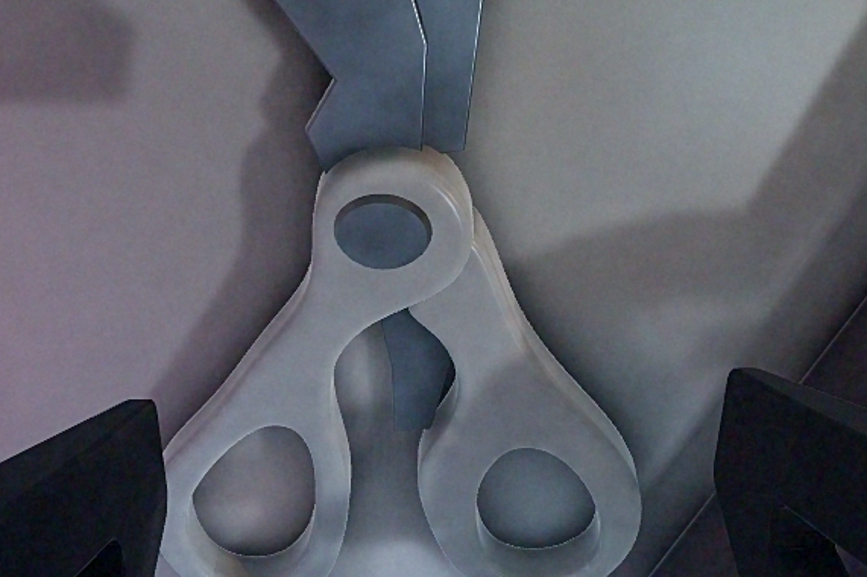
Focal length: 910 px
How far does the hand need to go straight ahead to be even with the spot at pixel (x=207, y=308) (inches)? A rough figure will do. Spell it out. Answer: three inches
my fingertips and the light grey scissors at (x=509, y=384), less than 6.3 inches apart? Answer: yes
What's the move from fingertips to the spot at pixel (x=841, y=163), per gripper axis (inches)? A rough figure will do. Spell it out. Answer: three inches to the right, zero inches up and two inches forward
